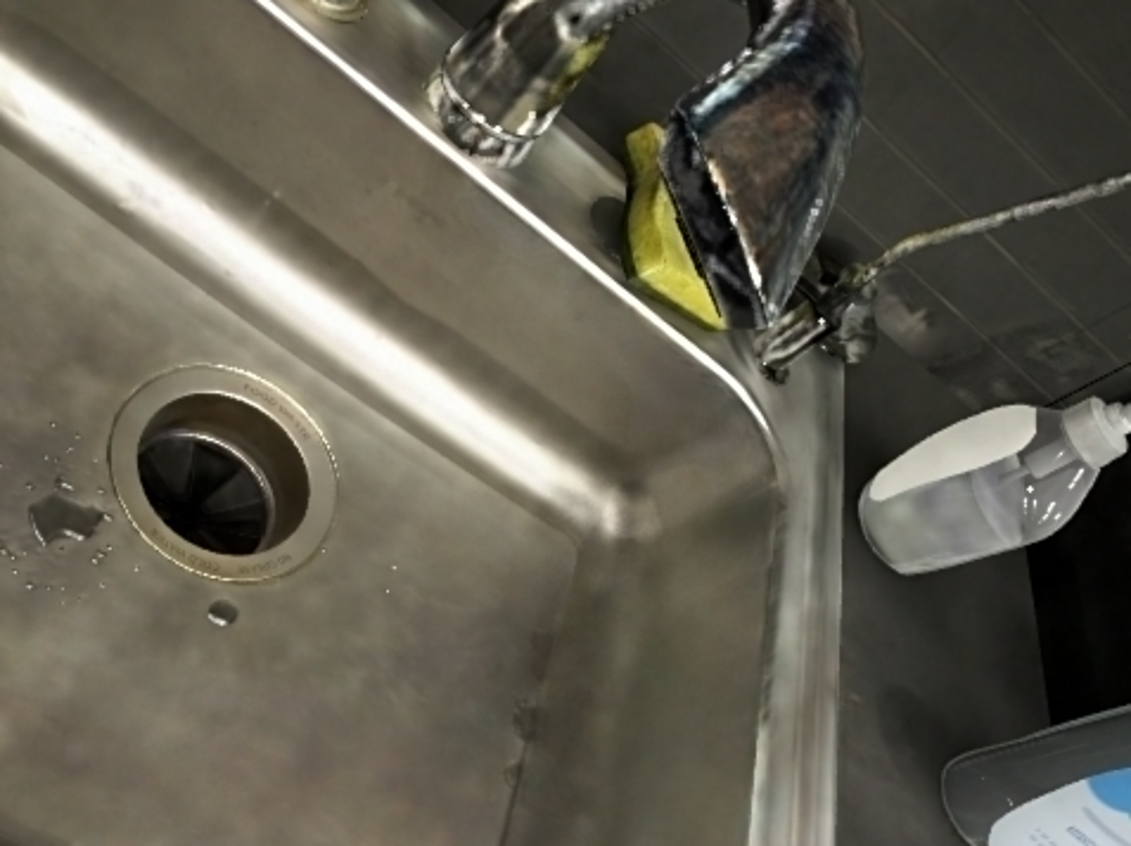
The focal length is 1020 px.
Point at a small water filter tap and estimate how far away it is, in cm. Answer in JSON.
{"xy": [807, 335], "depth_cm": 55.7}
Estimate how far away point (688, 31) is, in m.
0.588
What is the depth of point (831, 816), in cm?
43.0
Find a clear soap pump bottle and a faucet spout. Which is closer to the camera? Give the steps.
Clear soap pump bottle: pixel (987, 489), depth ≈ 49.9 cm
Faucet spout: pixel (750, 133), depth ≈ 23.2 cm
Comparison: 23.2 < 49.9
Closer: faucet spout
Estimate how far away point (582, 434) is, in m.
0.604
